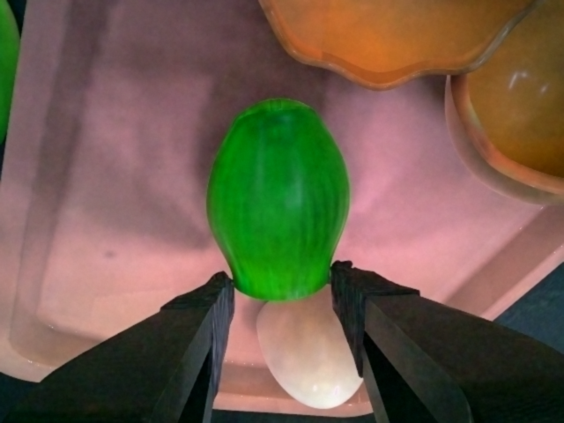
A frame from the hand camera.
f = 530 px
- the green toy vegetable at (273, 213) camera distance: 117 millimetres
- width (the green toy vegetable at (273, 213)): 35 millimetres
